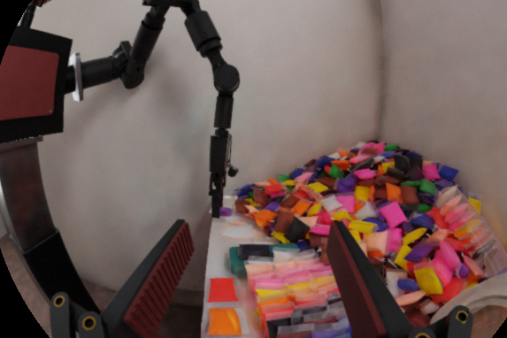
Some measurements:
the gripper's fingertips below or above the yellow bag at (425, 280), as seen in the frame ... Above
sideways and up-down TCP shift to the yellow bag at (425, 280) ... Right by 25.9 centimeters and down by 17.4 centimeters
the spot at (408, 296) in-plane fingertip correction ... Right by 23.0 centimeters and down by 19.9 centimeters
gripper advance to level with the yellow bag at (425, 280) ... 4.6 centimeters
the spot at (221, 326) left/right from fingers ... Left by 7.0 centimeters
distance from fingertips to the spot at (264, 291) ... 23.3 centimeters
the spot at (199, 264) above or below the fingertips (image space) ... Below
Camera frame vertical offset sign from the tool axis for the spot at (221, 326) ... Down
